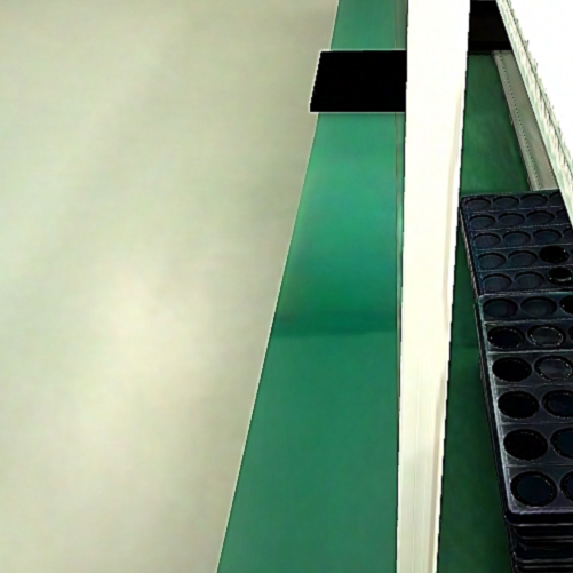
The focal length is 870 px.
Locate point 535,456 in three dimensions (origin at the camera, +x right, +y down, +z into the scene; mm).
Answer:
(290, 198, 998)

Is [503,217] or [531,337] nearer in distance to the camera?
[531,337]

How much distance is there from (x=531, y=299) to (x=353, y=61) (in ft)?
4.584

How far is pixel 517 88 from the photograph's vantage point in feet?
7.335

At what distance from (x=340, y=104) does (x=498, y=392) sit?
1277 mm

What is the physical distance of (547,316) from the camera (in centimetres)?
120.6

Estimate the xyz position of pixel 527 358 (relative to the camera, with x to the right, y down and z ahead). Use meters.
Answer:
(0.321, 0.096, 1.137)

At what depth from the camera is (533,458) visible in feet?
3.271

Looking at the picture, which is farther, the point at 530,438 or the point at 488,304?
the point at 488,304

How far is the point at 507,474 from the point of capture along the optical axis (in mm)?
978

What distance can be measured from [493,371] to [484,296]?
0.527ft

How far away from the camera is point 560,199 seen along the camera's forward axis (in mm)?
1661

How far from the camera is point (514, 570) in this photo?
1.004 metres

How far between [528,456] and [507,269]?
0.542 meters

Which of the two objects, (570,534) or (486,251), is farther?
(486,251)

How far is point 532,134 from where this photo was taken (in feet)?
6.568

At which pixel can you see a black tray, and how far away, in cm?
[548, 304], 123.6 cm

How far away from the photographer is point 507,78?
2298 mm
